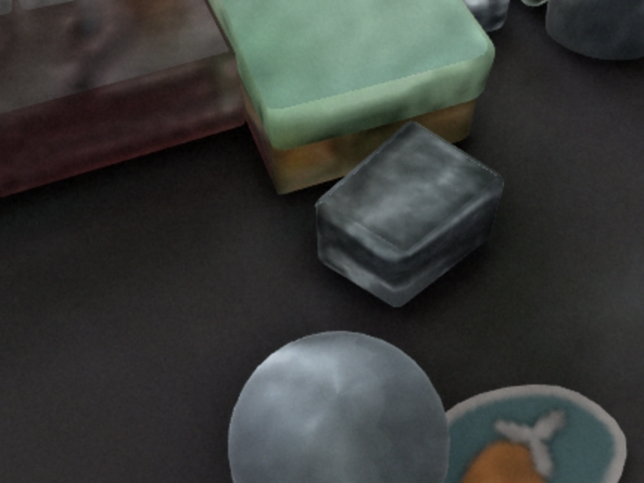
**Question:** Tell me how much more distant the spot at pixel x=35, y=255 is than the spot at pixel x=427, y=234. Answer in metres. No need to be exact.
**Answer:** 0.04 meters

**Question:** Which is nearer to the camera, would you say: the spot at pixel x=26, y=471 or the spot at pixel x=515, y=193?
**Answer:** the spot at pixel x=26, y=471

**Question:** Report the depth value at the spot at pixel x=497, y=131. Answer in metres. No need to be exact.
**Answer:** 0.30 meters

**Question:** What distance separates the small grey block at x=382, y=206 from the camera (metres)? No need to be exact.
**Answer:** 0.24 meters

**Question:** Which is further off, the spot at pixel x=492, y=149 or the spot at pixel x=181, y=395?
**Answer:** the spot at pixel x=492, y=149

